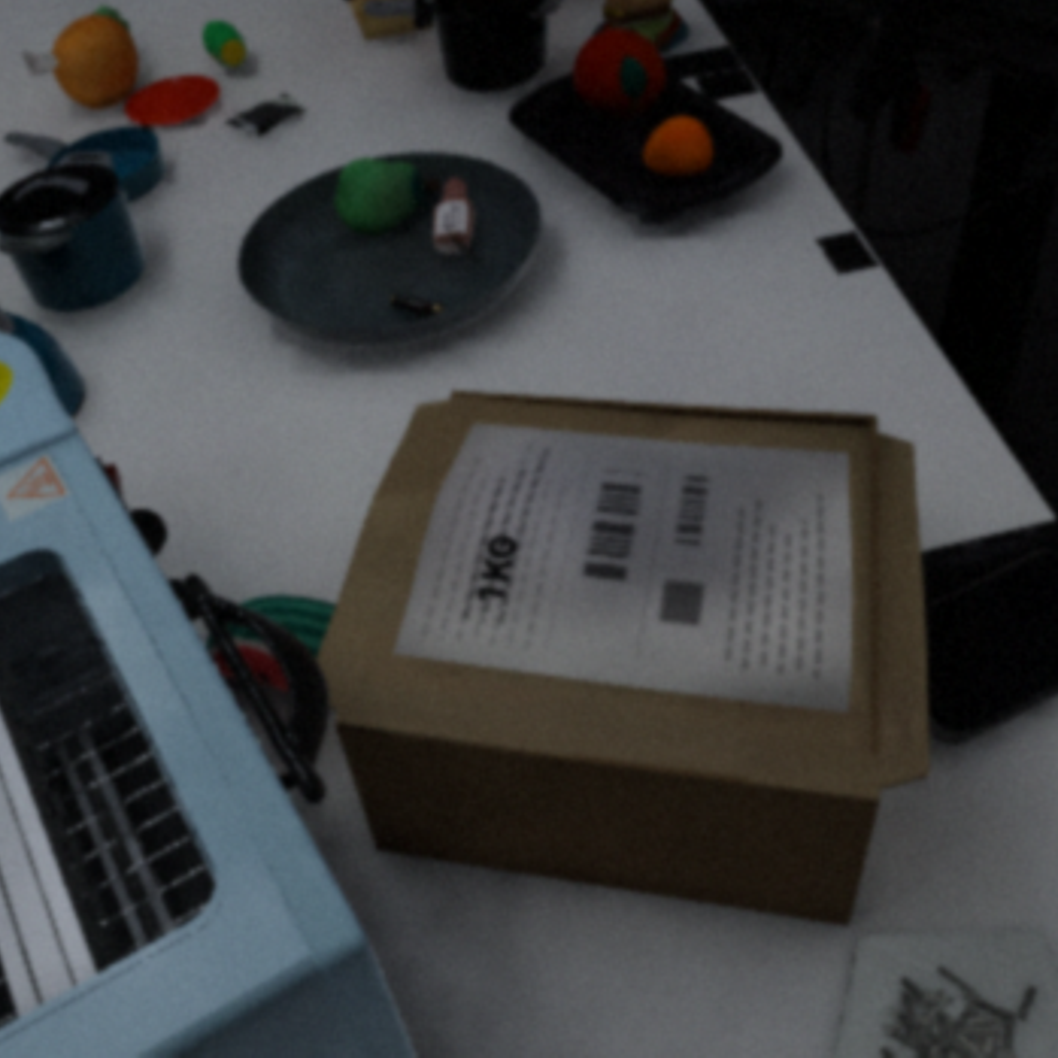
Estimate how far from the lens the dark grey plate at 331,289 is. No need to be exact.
Its depth is about 99 cm.
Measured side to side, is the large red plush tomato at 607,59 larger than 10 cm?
No
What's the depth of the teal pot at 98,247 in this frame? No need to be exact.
It's about 100 cm away.
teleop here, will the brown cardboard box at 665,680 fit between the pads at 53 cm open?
Yes
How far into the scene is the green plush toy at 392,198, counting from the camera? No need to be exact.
101 cm, roughly.
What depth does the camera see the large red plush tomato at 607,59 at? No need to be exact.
Roughly 105 cm from the viewpoint.
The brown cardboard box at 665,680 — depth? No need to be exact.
I'd estimate 55 cm.
